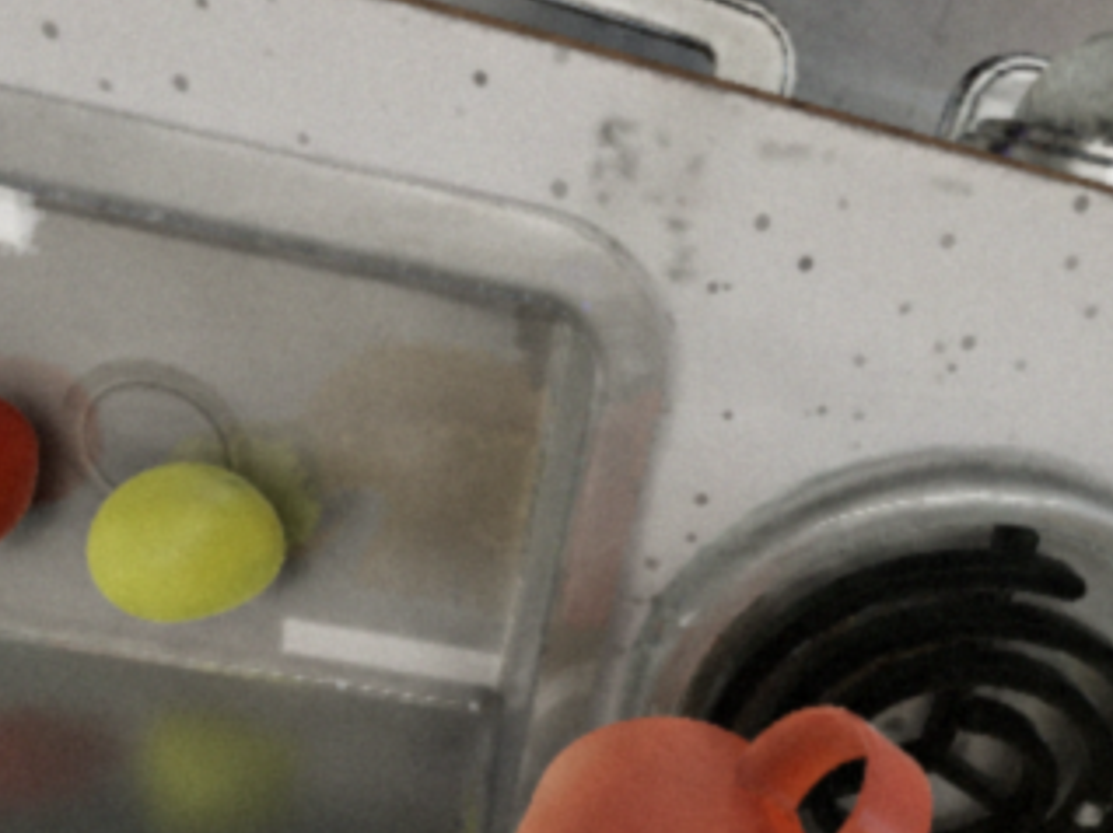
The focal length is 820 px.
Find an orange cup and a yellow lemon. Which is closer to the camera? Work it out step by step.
Orange cup: at (680, 810), depth ≈ 11.0 cm
Yellow lemon: at (187, 516), depth ≈ 19.7 cm
Compare the depths: 11.0 < 19.7
Closer to the camera: orange cup
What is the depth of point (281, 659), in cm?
25.4
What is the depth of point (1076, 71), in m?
0.182
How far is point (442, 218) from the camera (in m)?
0.136
